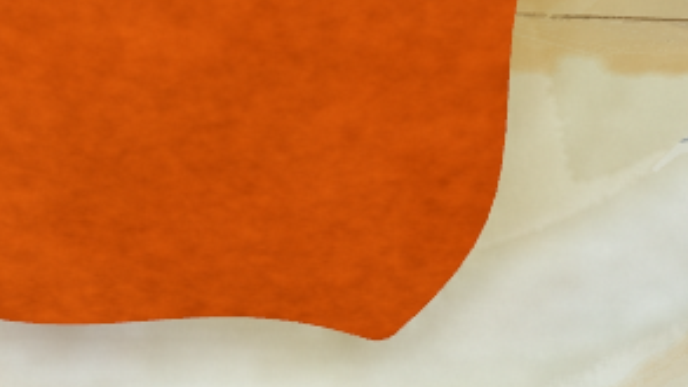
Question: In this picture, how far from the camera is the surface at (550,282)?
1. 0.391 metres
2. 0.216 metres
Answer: 2.

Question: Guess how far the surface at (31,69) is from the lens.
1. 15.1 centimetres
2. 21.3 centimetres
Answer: 1.

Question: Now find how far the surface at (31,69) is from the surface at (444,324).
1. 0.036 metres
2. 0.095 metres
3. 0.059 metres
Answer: 2.

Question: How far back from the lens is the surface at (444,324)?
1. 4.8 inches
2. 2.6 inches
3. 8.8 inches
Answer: 3.

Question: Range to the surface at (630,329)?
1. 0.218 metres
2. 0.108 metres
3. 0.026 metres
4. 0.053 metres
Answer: 1.

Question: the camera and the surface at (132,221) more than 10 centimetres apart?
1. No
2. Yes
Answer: 2.

